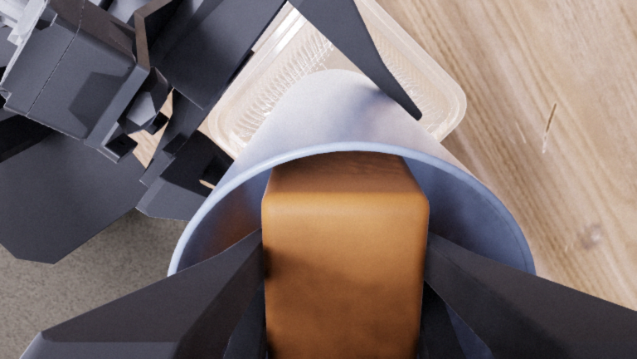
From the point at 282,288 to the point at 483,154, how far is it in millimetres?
287

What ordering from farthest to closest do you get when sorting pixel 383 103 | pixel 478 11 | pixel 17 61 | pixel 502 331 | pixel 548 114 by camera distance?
1. pixel 548 114
2. pixel 478 11
3. pixel 383 103
4. pixel 17 61
5. pixel 502 331

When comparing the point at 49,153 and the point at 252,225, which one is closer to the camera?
the point at 252,225

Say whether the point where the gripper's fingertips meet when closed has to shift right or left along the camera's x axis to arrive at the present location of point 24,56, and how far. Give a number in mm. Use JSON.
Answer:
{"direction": "left", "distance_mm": 68}

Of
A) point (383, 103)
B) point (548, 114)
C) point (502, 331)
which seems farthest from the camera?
point (548, 114)

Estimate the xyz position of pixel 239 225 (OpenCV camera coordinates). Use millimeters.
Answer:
(-30, 17, 175)

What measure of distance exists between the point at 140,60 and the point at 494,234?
10.0 centimetres

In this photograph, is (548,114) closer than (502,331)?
No

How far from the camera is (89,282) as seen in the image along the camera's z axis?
1.427m

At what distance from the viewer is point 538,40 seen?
1.071 feet

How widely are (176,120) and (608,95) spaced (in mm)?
303

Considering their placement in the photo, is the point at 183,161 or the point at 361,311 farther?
the point at 183,161

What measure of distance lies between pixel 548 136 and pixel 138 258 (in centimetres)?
129.0

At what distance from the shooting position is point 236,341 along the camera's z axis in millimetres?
109

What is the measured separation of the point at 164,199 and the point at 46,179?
100.3 cm

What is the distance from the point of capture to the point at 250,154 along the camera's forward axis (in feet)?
0.382

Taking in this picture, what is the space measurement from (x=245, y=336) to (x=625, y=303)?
41.7 centimetres

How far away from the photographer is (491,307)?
0.072 metres

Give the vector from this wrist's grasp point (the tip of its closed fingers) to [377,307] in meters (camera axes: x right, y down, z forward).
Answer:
(0.008, 0.011, -0.022)

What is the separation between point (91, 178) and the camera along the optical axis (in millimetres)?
1034

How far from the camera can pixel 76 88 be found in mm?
105

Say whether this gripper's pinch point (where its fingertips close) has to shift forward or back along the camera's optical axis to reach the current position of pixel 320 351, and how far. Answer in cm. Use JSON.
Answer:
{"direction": "back", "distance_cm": 1.8}

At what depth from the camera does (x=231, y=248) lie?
100 mm

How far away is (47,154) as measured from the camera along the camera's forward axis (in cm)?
101.4

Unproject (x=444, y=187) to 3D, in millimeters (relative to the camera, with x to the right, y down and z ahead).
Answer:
(46, 3, 171)

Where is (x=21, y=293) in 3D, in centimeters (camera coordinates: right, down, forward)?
(-91.8, 35.2, 144.4)

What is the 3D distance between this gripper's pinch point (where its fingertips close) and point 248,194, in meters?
0.072
